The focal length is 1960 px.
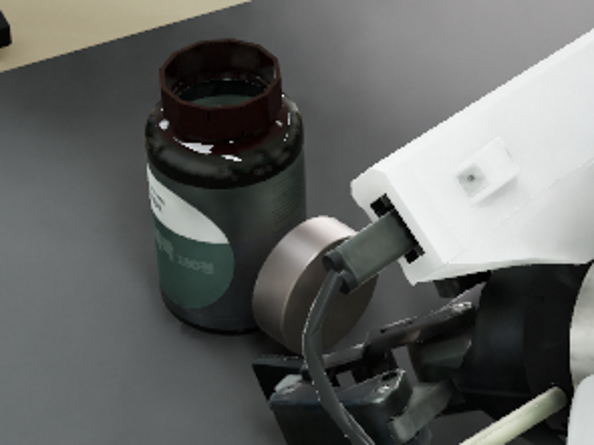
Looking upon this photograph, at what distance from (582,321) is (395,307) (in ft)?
0.743

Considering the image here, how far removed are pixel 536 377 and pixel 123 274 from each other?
0.872 feet

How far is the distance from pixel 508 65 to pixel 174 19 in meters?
1.402

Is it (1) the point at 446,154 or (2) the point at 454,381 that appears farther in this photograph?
(2) the point at 454,381

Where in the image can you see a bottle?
(240, 160)

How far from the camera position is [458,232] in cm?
58.1

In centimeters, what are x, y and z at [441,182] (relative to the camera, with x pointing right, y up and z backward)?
(4.3, 1.2, -58.4)

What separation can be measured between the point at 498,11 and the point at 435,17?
32 millimetres

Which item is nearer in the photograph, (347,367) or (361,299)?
(347,367)

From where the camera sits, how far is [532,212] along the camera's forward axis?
595 millimetres

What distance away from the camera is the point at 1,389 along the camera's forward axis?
79.7 cm

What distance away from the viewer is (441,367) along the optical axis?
26.34 inches

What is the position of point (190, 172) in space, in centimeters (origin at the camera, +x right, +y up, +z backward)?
(-4.1, 2.0, -76.1)

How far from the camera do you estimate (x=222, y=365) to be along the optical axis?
804 millimetres

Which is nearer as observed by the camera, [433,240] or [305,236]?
[433,240]

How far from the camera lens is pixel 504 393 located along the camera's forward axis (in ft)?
2.134

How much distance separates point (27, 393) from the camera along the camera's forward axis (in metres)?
0.795

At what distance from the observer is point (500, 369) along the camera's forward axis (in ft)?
2.126
